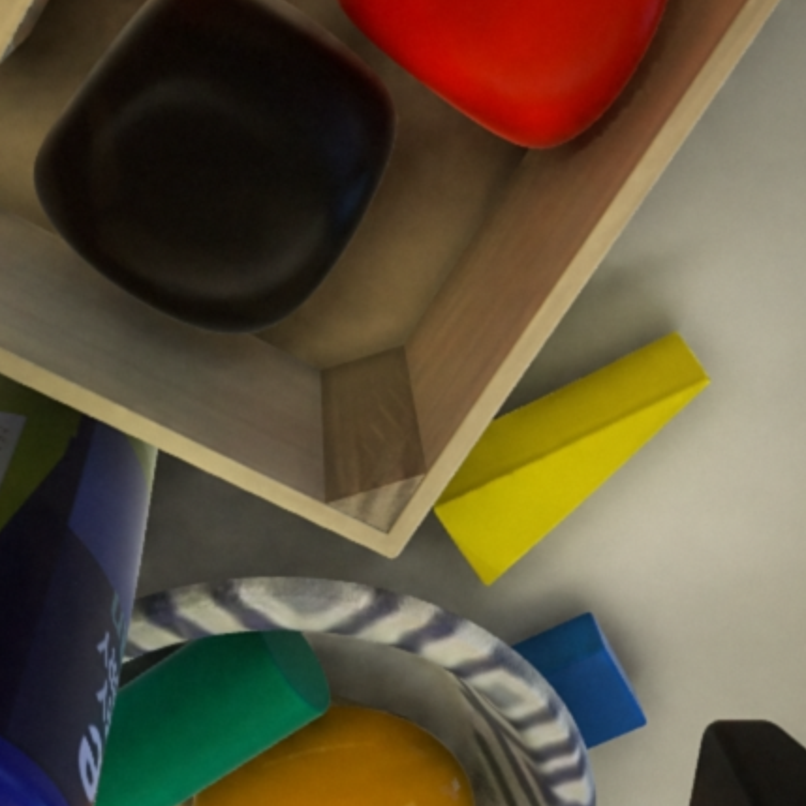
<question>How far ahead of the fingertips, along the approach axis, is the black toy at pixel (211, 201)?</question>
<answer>Around 13.2 centimetres forward.</answer>
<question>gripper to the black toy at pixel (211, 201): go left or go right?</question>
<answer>Going by the photo, left.</answer>
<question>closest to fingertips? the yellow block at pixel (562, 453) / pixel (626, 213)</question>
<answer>Nearer: pixel (626, 213)</answer>
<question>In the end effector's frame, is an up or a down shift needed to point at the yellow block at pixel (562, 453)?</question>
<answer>Move down.</answer>
